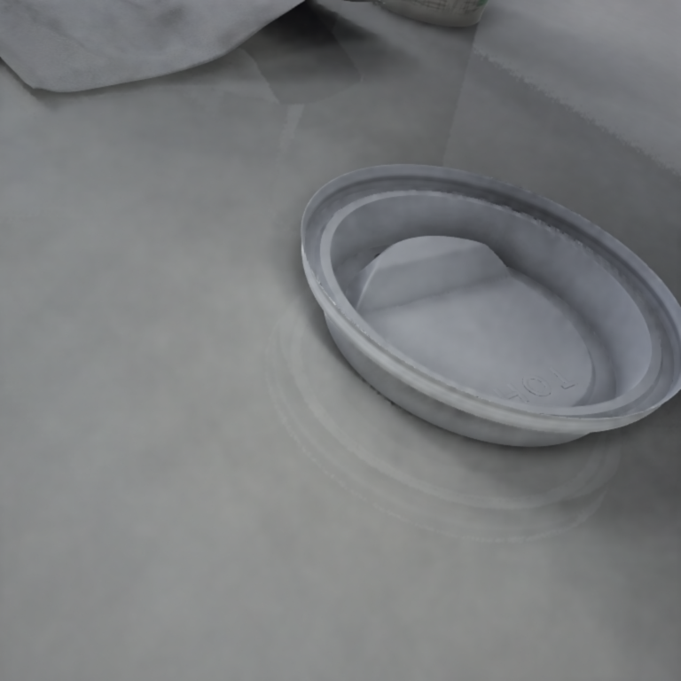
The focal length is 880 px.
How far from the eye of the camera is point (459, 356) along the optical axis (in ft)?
0.644

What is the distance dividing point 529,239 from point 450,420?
0.242 feet

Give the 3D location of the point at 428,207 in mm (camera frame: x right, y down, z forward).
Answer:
(23, -34, 227)

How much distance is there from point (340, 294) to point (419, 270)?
0.034 metres

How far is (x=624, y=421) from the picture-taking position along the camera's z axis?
6.78 inches

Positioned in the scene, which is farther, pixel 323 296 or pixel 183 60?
pixel 183 60

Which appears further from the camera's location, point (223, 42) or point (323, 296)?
point (223, 42)

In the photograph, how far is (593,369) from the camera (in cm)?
20.8

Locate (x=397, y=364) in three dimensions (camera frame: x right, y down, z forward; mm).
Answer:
(11, 5, 166)

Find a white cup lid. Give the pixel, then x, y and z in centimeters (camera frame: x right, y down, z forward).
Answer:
(577, 327), at (6.0, -0.3, 22.2)

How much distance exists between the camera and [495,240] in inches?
9.19

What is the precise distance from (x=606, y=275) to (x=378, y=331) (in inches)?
2.52

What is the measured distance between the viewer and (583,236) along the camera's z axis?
22.9cm

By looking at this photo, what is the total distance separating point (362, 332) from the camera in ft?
0.550

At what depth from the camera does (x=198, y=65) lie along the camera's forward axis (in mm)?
273

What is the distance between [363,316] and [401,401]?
27 mm

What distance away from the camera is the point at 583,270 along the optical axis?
22.4 cm
